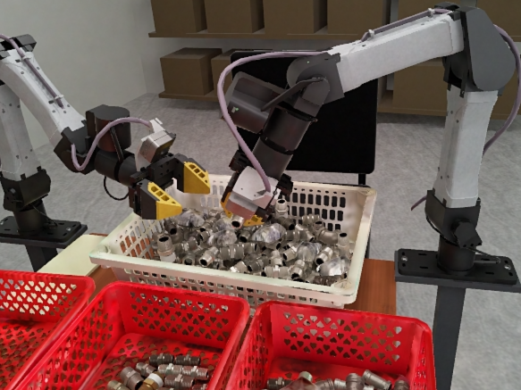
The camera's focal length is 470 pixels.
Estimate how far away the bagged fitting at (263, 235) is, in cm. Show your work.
True span ≈ 6.8 cm
Opposite edges: (251, 240), (285, 228)
Span in pixels = √((285 - 251)² + (240 - 228)²) = 36 px
Depth = focal length · true span / span in pixels = 470 · 6.8 / 36 = 88.8 cm
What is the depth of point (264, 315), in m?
0.692
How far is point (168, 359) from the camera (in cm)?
70.6
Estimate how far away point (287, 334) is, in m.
0.704
